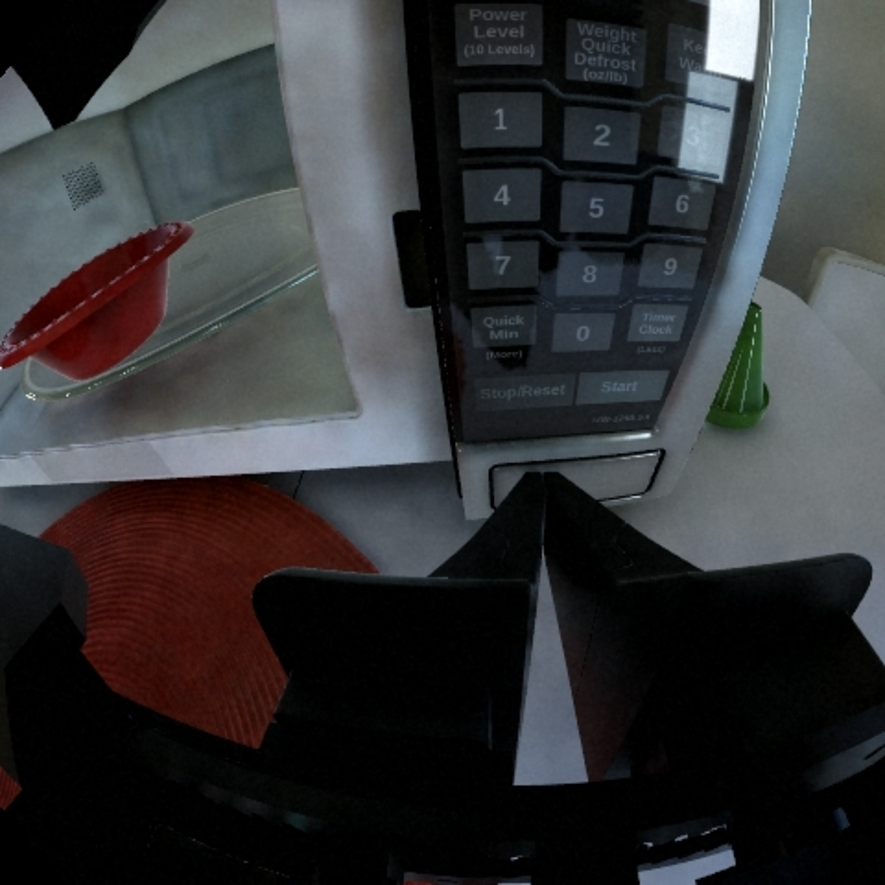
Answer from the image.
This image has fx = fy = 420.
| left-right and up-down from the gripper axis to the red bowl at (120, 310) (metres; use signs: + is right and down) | [-0.20, -0.06] |
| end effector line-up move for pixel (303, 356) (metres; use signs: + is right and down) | [-0.11, -0.02] |
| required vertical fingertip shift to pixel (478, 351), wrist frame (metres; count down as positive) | -0.03 |
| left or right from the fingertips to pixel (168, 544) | left |
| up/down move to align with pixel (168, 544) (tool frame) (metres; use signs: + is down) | 0.07 |
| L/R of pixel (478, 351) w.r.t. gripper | left |
